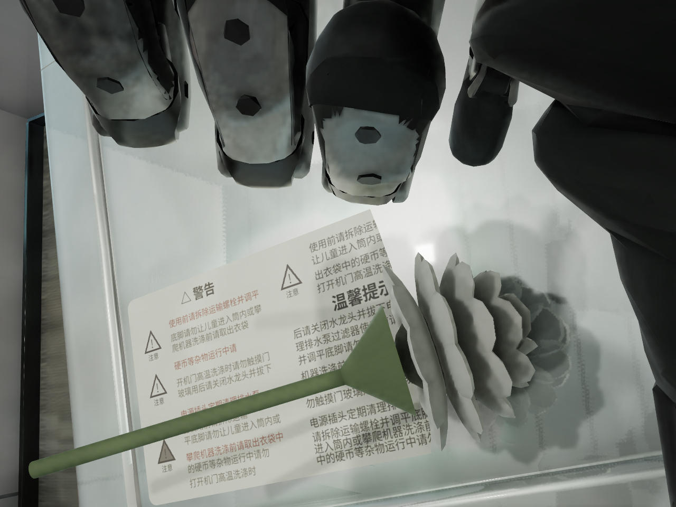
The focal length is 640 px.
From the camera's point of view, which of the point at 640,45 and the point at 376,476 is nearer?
the point at 640,45

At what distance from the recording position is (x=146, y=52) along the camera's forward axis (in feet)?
0.22

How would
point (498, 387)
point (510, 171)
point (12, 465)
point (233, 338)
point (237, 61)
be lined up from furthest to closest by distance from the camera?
point (12, 465)
point (233, 338)
point (510, 171)
point (498, 387)
point (237, 61)

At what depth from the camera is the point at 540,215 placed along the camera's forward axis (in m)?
0.20

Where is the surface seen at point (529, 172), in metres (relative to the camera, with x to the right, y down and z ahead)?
(0.062, -0.026, 0.207)

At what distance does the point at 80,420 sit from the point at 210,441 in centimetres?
7.6

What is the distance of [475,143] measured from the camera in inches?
5.39

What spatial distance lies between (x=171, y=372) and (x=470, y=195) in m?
0.14

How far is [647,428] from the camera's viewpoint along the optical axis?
180 mm

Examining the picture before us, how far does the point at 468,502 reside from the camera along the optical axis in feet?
0.65

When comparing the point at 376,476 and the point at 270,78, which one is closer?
the point at 270,78

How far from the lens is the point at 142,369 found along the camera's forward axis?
0.28m

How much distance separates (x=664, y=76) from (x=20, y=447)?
68.38 inches

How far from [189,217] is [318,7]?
103 millimetres

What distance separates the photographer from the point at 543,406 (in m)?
0.20

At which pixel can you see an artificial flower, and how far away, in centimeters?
[454, 335], 16.1 centimeters

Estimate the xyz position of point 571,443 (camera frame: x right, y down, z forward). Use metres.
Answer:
(0.069, 0.056, 0.189)

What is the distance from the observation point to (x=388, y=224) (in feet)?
0.75
